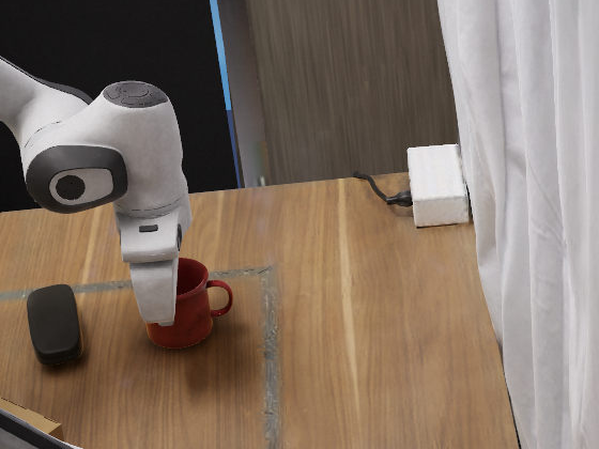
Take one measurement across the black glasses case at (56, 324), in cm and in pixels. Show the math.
Actual size ≈ 6.3 cm
Opposite edges: (29, 329), (80, 320)
Size in pixels = √((80 - 29)² + (329 - 320)²) = 52 px
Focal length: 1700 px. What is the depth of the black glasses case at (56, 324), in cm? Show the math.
Distance from the camera = focal length × actual size / size in pixels = 1700 × 6.3 / 52 = 206.0 cm
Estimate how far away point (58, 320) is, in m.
2.100
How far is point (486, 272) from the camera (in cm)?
199.4
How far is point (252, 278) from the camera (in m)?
2.200
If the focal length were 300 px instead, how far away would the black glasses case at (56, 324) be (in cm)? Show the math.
Distance from the camera = focal length × actual size / size in pixels = 300 × 6.3 / 52 = 36.3 cm
